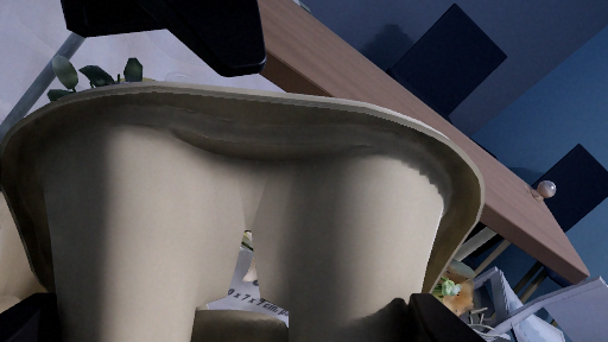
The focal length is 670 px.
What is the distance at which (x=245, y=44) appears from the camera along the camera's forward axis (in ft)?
0.51

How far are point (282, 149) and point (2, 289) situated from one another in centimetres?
19.3

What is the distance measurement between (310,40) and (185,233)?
268 mm

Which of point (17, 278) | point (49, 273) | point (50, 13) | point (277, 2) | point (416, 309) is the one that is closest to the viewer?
point (416, 309)

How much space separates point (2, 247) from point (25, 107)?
0.562 ft

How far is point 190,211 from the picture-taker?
0.13 m

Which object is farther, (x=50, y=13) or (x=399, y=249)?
(x=50, y=13)

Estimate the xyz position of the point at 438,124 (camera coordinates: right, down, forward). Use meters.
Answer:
(0.096, -0.033, 0.477)

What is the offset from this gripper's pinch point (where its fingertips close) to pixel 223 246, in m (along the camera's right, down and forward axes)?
(-0.003, -0.012, 0.000)

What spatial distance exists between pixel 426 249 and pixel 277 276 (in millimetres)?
33

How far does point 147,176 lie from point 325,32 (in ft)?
1.01

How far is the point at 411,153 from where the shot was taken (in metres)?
0.14

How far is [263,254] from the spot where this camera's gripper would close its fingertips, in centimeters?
1.1

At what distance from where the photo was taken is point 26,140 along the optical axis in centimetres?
13.9

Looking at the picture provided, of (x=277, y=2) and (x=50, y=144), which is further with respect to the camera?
(x=277, y=2)

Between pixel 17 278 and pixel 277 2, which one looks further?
pixel 277 2

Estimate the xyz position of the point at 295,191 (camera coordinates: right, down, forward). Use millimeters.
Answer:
(-2, 4, 135)

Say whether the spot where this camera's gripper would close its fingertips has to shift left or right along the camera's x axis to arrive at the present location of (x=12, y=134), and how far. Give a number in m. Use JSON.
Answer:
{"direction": "left", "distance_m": 0.044}

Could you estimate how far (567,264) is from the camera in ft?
1.59

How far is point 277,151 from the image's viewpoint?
0.14 meters

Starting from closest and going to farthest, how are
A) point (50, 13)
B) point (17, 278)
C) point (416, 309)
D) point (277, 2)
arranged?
1. point (416, 309)
2. point (17, 278)
3. point (277, 2)
4. point (50, 13)

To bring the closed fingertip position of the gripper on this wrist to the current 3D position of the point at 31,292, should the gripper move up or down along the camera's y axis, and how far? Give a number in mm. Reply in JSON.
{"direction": "down", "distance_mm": 25}

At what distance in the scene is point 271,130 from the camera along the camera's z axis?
135 mm

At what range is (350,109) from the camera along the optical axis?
0.13 m

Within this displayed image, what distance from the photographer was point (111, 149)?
128 millimetres

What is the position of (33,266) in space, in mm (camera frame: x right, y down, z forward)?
(-71, 25, 175)

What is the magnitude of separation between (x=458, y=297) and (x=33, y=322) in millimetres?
447
